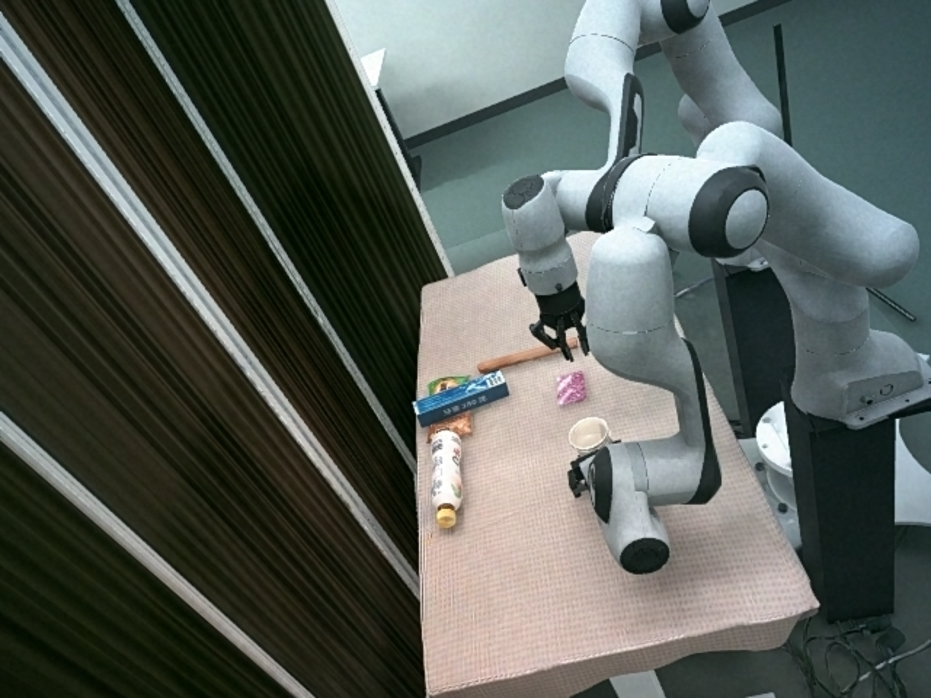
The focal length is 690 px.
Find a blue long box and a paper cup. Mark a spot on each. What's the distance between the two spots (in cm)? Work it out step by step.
Blue long box: pixel (457, 399), depth ≈ 151.1 cm
Paper cup: pixel (585, 431), depth ≈ 125.4 cm
Gap in the image plane ≈ 24.0 cm
Depth gap = 151.1 − 125.4 = 25.7 cm
Straight-line distance = √(gap in the image plane² + depth gap²) = √(24.0² + 25.7²) = 35.2 cm
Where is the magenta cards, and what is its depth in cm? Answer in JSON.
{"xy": [575, 388], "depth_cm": 146.7}
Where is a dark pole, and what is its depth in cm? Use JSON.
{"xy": [783, 114], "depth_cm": 214.7}
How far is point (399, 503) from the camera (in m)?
2.05
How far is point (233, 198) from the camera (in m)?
1.67
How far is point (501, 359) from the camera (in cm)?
160.7
